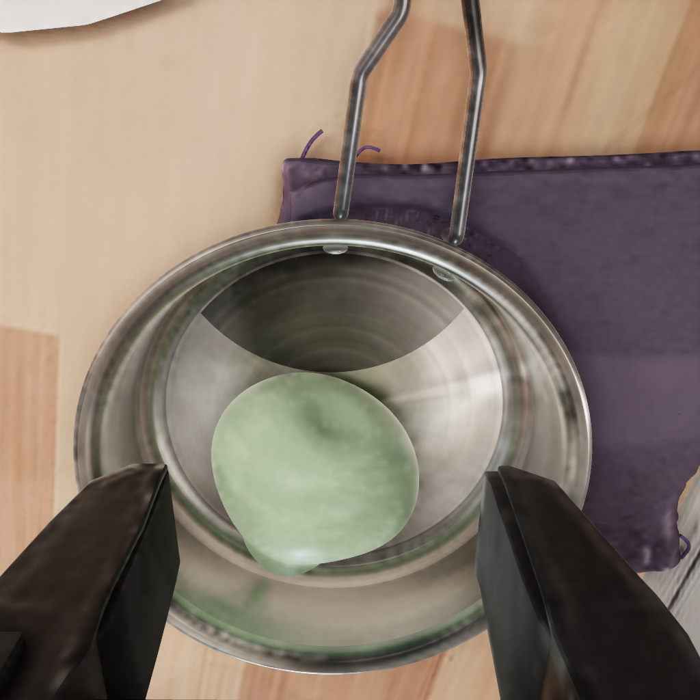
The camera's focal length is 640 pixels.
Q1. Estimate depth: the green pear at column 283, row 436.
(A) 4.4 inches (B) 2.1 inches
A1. A

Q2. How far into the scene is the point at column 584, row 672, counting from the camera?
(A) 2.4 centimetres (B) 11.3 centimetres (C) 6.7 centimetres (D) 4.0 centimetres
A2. C

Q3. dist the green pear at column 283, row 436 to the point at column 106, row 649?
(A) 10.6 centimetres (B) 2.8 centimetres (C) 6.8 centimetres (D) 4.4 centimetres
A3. D

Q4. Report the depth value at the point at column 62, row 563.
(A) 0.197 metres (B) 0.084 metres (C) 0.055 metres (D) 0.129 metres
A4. B

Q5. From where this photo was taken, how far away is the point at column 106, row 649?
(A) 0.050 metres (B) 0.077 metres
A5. B

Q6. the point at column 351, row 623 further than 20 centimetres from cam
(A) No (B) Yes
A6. A

